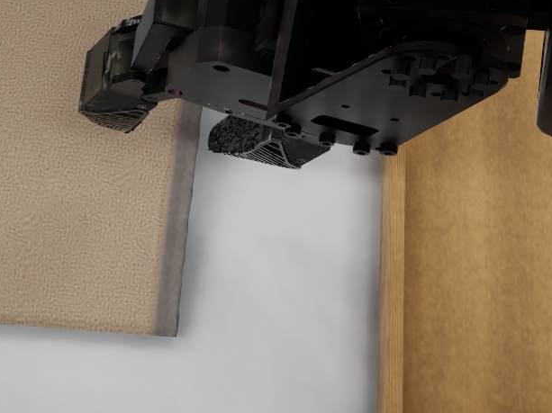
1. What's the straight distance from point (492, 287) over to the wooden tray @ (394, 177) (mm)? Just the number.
70
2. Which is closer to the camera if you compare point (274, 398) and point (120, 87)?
point (120, 87)
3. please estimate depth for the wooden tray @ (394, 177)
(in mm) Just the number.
590
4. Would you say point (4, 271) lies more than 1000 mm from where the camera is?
no
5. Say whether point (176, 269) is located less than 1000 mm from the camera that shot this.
yes
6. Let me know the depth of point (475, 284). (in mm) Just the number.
586
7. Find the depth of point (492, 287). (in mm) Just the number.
586
